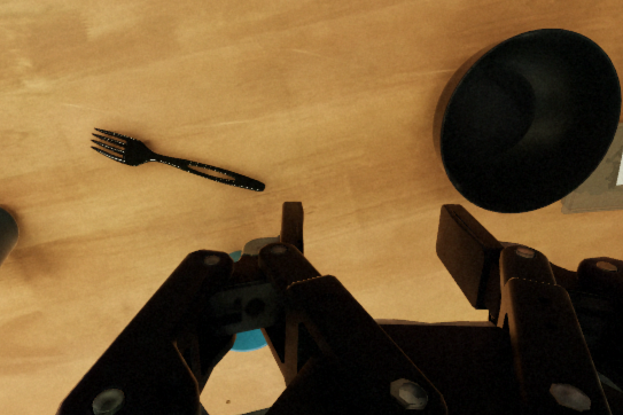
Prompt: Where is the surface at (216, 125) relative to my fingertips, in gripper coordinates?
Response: 0.103m to the left; 0.018m down; 0.257m forward.

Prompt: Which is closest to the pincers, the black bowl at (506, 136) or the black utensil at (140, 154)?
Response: The black utensil.

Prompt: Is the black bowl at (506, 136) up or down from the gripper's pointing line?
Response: Down.

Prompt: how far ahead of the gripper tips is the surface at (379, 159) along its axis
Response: Approximately 0.279m.

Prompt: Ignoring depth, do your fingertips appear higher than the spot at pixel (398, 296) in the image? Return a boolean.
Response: True.

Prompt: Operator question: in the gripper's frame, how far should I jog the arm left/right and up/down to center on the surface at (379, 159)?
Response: 0.066m to the right; 0.060m down.

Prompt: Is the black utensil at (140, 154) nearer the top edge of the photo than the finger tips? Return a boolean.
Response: True.

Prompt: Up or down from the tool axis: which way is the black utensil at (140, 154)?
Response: Down.

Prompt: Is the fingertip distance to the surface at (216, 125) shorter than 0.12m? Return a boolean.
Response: False

